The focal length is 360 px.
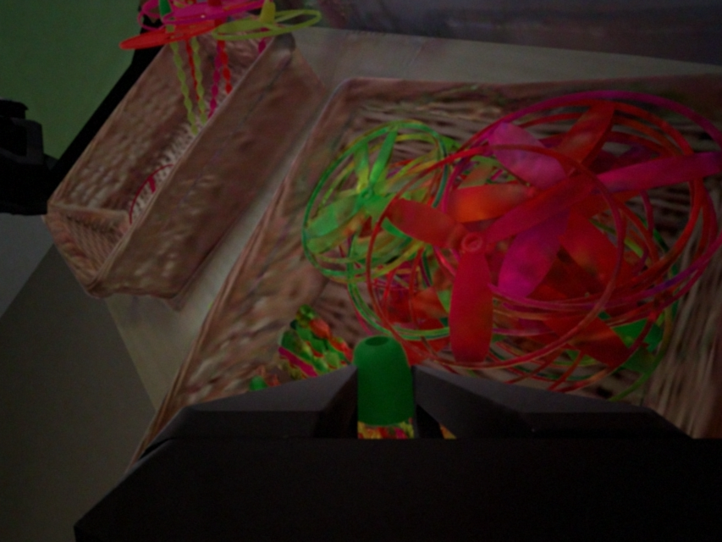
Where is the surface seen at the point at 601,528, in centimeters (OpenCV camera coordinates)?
(2.0, 2.2, 3.0)

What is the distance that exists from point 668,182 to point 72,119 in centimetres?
99.5

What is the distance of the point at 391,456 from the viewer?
3.6 centimetres

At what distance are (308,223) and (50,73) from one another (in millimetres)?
781

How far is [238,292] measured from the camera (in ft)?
0.97

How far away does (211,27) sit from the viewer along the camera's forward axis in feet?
1.48

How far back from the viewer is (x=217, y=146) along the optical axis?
16.35 inches

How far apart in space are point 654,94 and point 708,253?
10.1 cm

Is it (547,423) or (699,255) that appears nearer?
(547,423)

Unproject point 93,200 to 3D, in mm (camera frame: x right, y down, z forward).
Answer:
(-445, -118, 601)

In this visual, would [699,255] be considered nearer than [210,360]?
Yes

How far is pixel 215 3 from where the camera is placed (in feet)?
1.38

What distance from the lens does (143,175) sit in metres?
0.64

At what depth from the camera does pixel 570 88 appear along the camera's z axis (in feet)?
0.70

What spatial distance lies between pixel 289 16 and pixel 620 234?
452mm

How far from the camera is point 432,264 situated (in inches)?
8.72

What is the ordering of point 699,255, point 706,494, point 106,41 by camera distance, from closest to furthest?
point 706,494, point 699,255, point 106,41
